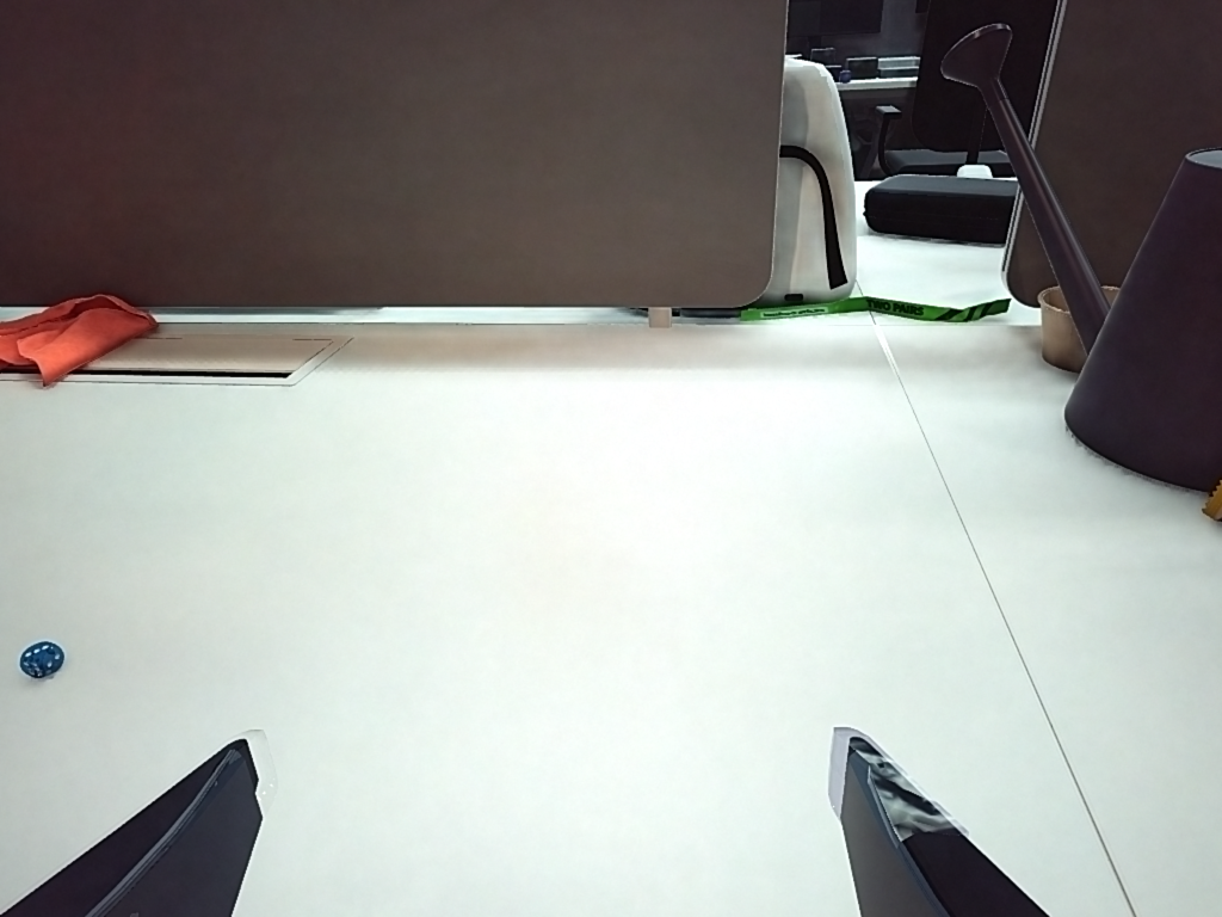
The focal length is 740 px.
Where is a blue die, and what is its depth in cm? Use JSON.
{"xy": [49, 656], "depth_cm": 34.9}
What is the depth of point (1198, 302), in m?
0.408
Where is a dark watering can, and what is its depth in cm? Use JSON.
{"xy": [1150, 332], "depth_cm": 43.3}
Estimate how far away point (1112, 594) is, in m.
0.363
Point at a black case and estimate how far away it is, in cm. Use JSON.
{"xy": [971, 217], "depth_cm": 89.7}
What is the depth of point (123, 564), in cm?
42.6
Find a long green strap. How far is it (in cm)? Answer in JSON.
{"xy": [906, 308], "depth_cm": 70.3}
